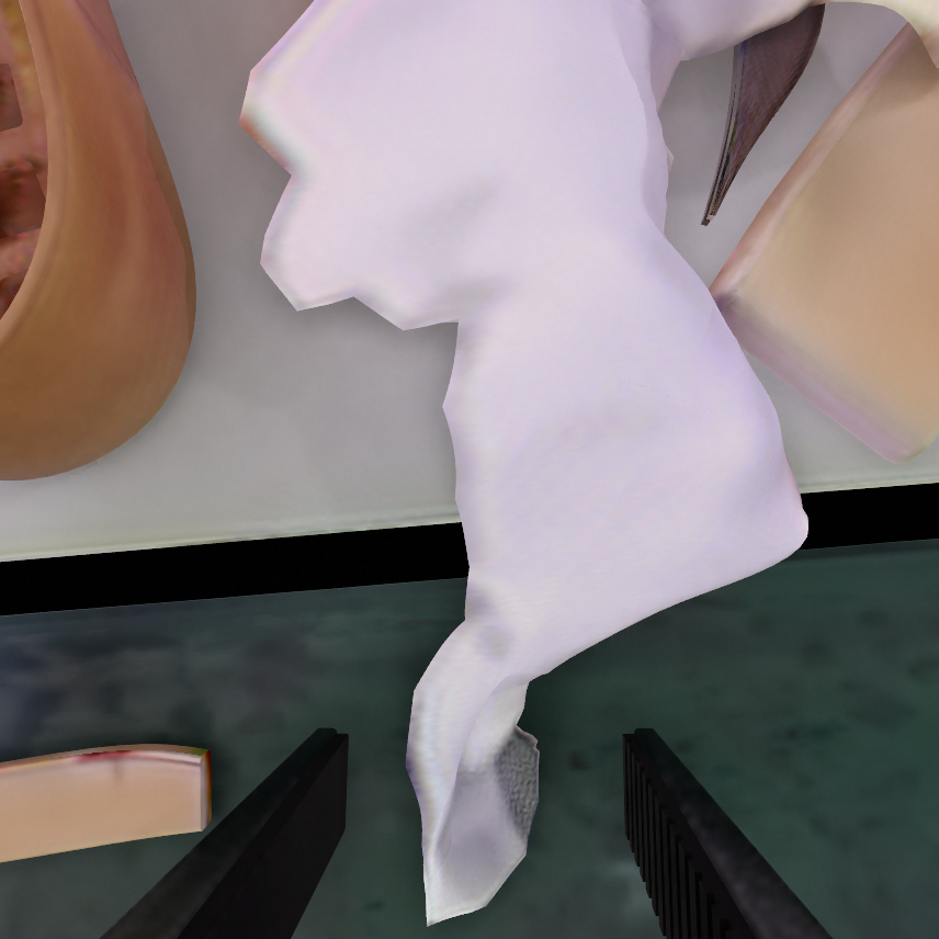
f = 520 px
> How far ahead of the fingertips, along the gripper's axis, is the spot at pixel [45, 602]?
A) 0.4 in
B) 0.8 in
B
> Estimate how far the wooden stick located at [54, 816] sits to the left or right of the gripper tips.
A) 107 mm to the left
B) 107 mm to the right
A
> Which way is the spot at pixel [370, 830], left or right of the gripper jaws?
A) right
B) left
B
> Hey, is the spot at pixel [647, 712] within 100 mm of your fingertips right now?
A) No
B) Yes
B
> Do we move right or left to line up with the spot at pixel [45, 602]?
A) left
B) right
A
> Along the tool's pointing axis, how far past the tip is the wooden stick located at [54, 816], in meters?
0.010 m
